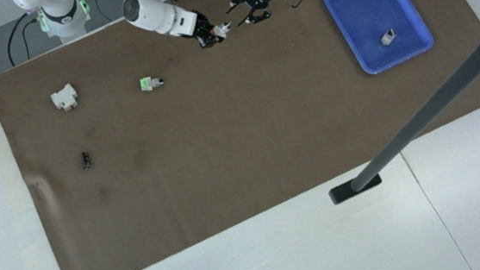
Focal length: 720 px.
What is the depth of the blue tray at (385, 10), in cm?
252.0
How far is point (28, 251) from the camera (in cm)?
226.1
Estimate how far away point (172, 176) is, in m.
2.315
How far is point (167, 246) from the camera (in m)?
2.249
